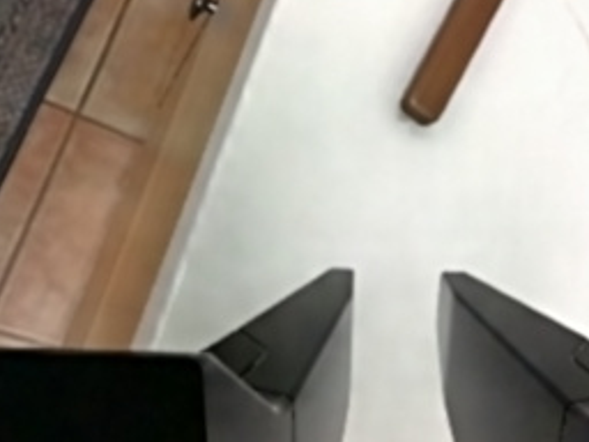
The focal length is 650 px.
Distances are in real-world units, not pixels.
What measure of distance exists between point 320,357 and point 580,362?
1.05 inches

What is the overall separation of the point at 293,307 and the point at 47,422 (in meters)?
0.049

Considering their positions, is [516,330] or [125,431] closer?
[125,431]

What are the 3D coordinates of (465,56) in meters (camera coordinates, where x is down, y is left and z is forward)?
(-0.054, -0.057, 0.211)

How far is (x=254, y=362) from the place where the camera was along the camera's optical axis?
2.51 inches

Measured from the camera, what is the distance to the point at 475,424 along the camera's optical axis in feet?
0.260

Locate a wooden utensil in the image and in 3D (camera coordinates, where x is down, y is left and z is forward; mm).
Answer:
(465, 5), at (-72, -58, 214)

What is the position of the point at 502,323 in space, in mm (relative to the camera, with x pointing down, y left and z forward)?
(12, -25, 75)

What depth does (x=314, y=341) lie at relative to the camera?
0.227 feet

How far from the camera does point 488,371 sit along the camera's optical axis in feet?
0.242

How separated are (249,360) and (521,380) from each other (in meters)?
0.028

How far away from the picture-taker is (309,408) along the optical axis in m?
0.063

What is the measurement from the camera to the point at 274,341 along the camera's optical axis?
0.069m

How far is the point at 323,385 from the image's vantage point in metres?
0.070

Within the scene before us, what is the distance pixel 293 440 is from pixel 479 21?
0.191 metres

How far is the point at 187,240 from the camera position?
187mm

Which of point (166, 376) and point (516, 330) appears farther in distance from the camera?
point (516, 330)
